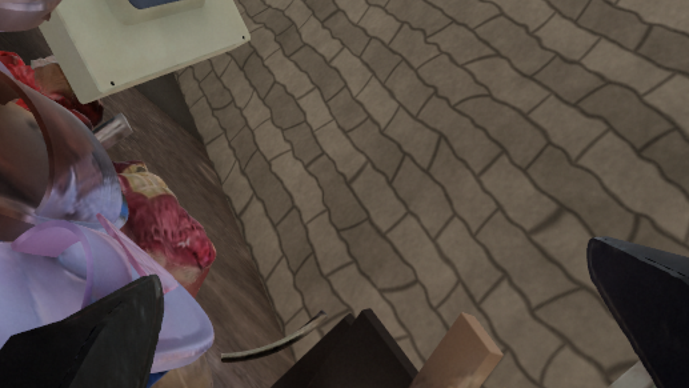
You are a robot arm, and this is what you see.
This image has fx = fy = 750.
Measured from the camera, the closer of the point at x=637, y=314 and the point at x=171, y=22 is the point at x=637, y=314.
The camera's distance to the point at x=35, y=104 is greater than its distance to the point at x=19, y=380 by 20cm.
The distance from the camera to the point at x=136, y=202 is 78cm.
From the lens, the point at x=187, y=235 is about 82cm away.
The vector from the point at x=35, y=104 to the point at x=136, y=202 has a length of 51cm.
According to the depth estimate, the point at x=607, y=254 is 13cm from the camera.
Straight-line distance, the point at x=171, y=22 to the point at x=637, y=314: 48cm.
